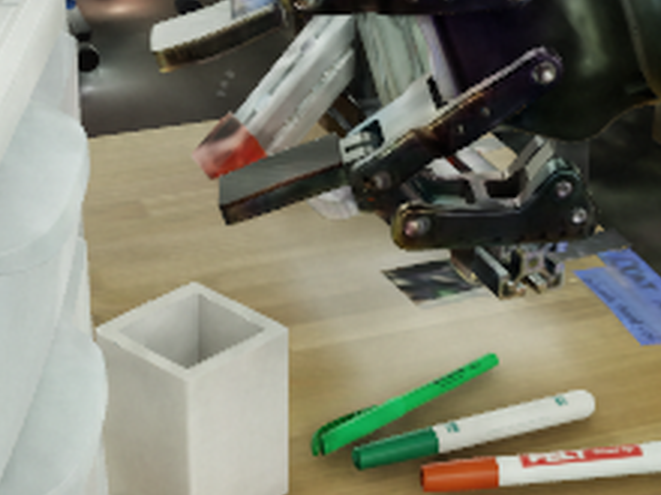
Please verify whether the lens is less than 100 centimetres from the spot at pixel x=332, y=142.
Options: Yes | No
Yes
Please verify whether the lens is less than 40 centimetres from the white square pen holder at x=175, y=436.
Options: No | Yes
No
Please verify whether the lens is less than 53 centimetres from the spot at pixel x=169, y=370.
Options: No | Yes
No
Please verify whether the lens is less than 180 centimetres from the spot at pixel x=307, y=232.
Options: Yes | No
Yes
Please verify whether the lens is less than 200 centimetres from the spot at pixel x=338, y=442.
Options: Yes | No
Yes
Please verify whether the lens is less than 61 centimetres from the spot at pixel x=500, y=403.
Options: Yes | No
No
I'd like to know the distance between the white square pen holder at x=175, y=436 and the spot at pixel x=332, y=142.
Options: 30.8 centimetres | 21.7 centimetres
30.8 centimetres
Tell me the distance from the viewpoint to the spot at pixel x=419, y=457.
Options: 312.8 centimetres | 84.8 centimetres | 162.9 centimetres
84.8 centimetres
